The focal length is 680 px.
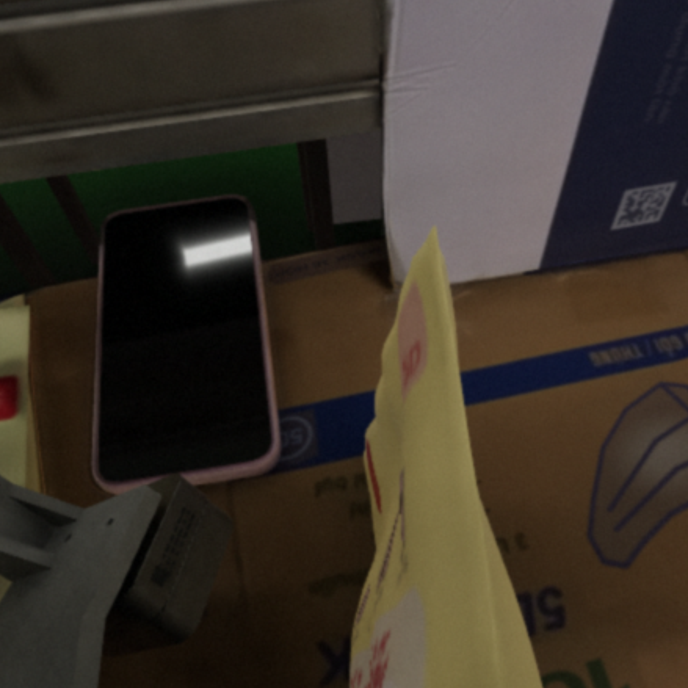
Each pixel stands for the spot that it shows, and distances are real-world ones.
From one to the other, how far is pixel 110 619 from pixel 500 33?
22.2 cm

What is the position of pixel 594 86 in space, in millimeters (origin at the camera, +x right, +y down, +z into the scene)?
(94, -94, 263)

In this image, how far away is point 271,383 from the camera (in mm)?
301

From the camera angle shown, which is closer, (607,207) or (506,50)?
(506,50)

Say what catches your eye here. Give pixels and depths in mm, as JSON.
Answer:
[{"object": "phone", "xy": [157, 284], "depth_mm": 338}]

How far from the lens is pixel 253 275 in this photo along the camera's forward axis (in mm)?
337

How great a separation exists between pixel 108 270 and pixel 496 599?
282mm

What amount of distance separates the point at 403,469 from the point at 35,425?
0.208 metres

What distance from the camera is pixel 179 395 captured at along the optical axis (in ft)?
0.986

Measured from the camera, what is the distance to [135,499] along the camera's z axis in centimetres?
17.6

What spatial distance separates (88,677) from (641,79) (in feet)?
0.877

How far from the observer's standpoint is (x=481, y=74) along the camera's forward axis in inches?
10.01

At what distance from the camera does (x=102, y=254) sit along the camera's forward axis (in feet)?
1.149

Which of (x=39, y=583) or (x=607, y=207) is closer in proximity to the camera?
(x=39, y=583)

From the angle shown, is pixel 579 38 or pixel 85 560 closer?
pixel 85 560

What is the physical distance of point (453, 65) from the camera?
25.1 centimetres

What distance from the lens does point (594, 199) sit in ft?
0.998

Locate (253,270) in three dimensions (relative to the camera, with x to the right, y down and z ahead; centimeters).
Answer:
(-4.4, -3.4, 33.8)
